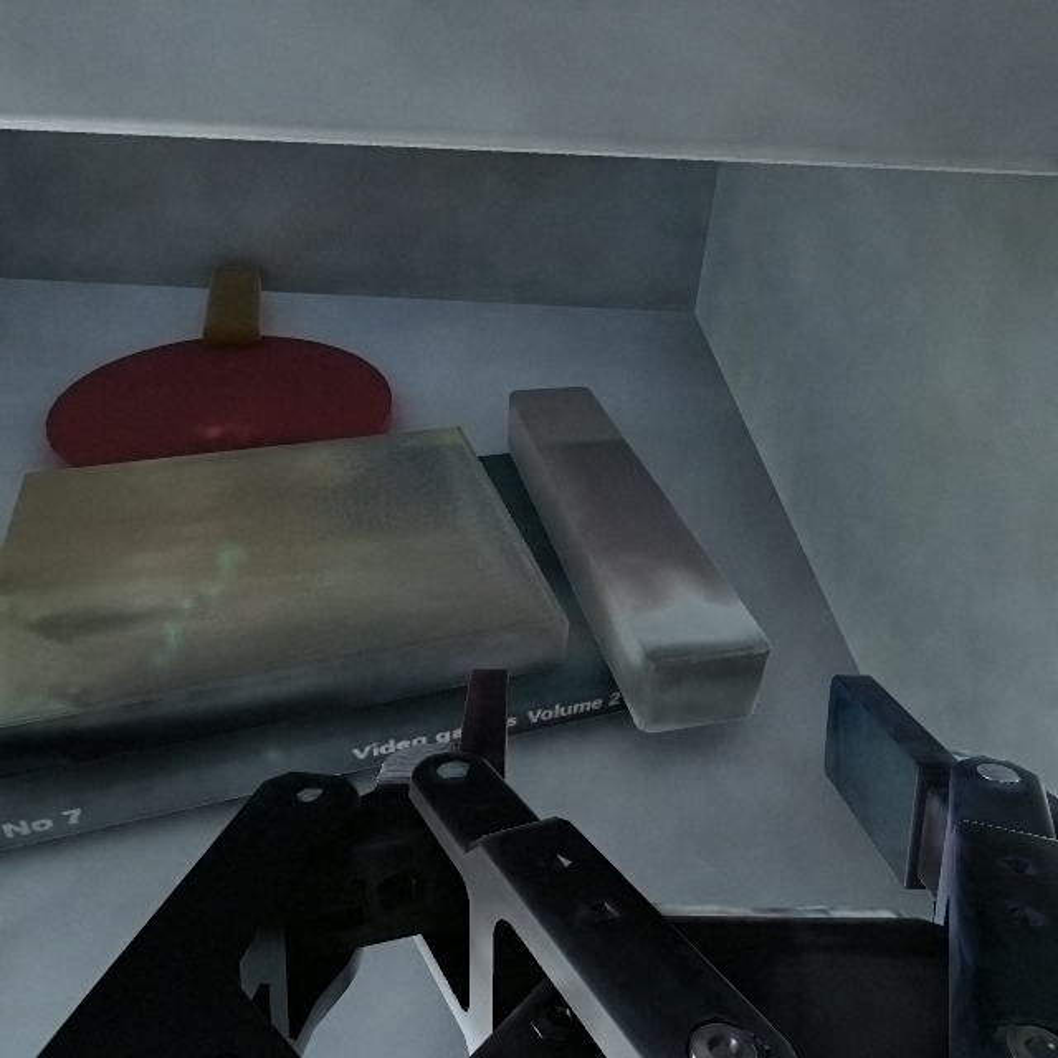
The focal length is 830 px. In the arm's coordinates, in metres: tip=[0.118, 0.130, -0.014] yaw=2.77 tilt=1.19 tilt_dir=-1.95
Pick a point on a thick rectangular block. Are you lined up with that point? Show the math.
Thick rectangular block: pixel (128, 632)
Spot straight below the gripper: (631, 871)
Gap right in the image ≈ -0.131 m
Gap up in the image ≈ 0.042 m
Image right, in the arm's axes = (cos(yaw), sin(yaw)) = (cos(2.77), sin(2.77)) = (-0.932, 0.363)
Image up, in the arm's axes = (-sin(yaw), cos(yaw)) = (-0.363, -0.932)
Move = gap right × image right + gap up × image up = -0.131 × (-0.932, 0.363) + 0.042 × (-0.363, -0.932) = (0.107, -0.087) m
Goal = tip + move = (0.118, 0.130) + (0.107, -0.087) = (0.225, 0.043) m
Distance to move = √(0.107² + (-0.087)²) = 0.138 m
Lined up (within 0.02 m)? 0.138 ≥ 0.02, so no
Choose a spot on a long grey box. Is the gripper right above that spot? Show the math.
Long grey box: pixel (614, 528)
Spot straight below the gripper: (631, 871)
Gap right in the image ≈ -0.001 m
Gap up in the image ≈ 0.089 m
Image right, in the arm's axes = (cos(yaw), sin(yaw)) = (cos(2.77), sin(2.77)) = (-0.932, 0.363)
Image up, in the arm's axes = (-sin(yaw), cos(yaw)) = (-0.363, -0.932)
Move = gap right × image right + gap up × image up = -0.001 × (-0.932, 0.363) + 0.089 × (-0.363, -0.932) = (-0.031, -0.083) m
Goal = tip + move = (0.118, 0.130) + (-0.031, -0.083) = (0.087, 0.047) m
Distance to move = √((-0.031)² + (-0.083)²) = 0.089 m
Lined up (within 0.02 m)? 0.089 ≥ 0.02, so no
